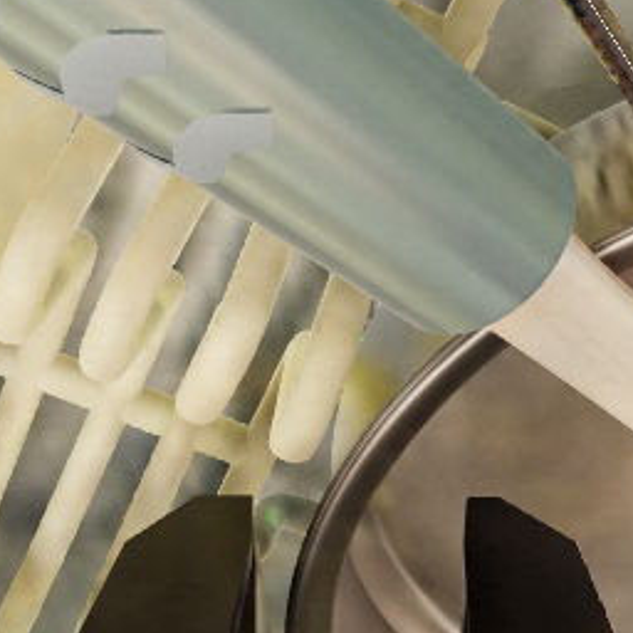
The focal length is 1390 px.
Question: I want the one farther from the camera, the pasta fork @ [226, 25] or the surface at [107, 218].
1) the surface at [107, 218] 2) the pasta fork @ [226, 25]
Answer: 1)

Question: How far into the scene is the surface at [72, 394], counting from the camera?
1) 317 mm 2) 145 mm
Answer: 2)

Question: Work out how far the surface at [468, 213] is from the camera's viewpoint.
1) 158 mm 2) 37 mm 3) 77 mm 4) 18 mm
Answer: 3)

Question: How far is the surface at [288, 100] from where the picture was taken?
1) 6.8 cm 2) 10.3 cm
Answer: 1)

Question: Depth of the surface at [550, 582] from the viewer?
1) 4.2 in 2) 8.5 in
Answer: 1)

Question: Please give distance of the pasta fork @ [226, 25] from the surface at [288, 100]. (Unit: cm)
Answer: 0.5 cm

